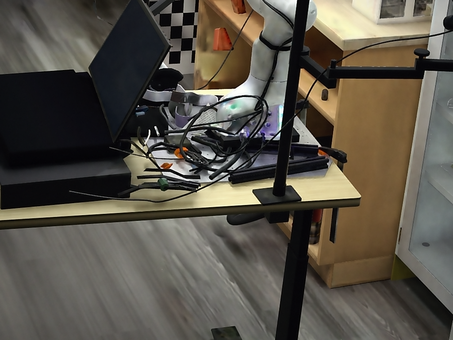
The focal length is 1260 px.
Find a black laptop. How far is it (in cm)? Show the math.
Pixel: (37, 118)
Edges: (1, 148), (167, 53)
Span in the image = sqrt((167 - 1)**2 + (148 - 53)**2) = 191 px
Physical span ~ 43.5 cm
Depth = focal length * physical span / span in the image = 1260 * 43.5 / 191 = 287.0 cm
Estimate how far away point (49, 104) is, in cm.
306.9
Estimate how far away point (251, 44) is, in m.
4.606
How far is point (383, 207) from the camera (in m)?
4.261
